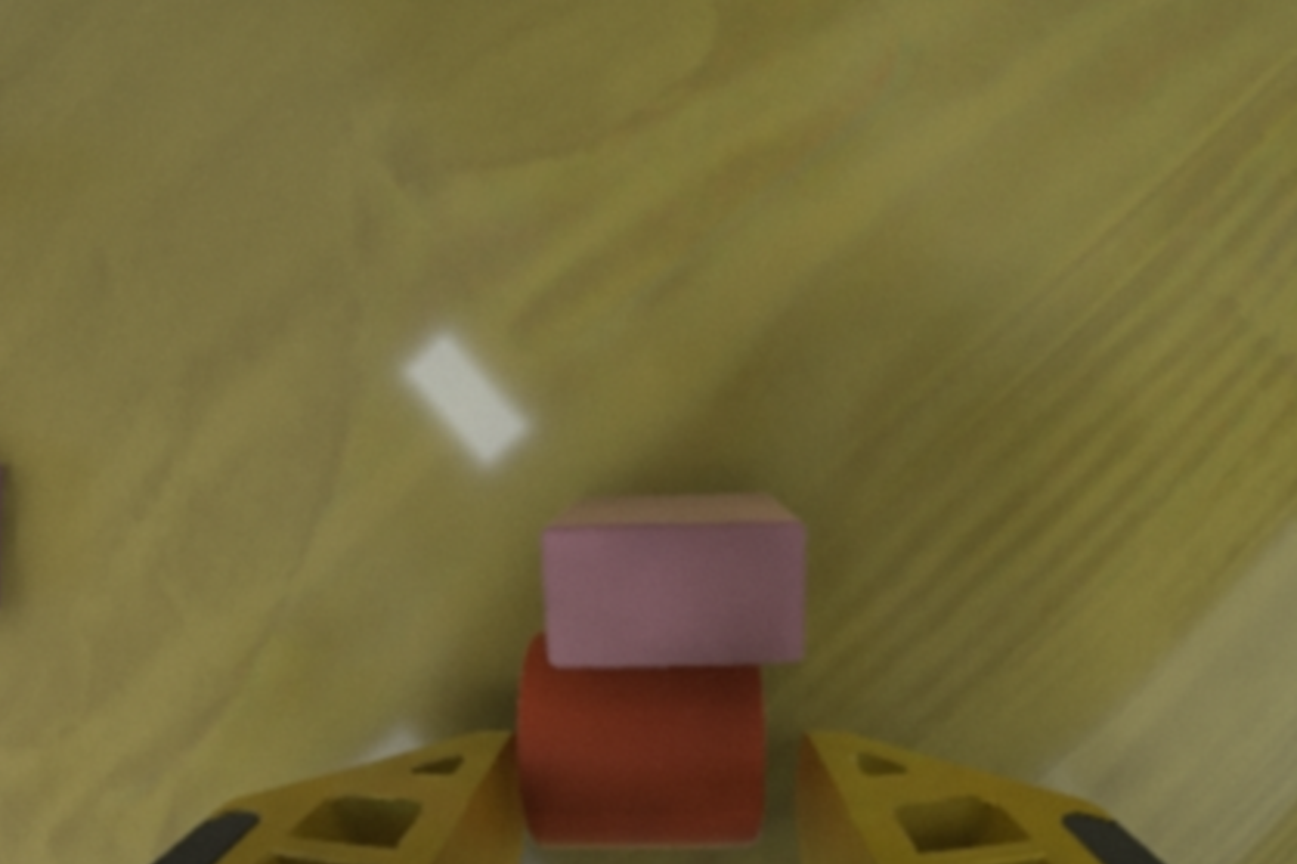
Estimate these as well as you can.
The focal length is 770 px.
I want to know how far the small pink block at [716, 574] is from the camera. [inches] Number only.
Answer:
3.1
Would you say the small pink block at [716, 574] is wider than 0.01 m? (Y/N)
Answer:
Y.
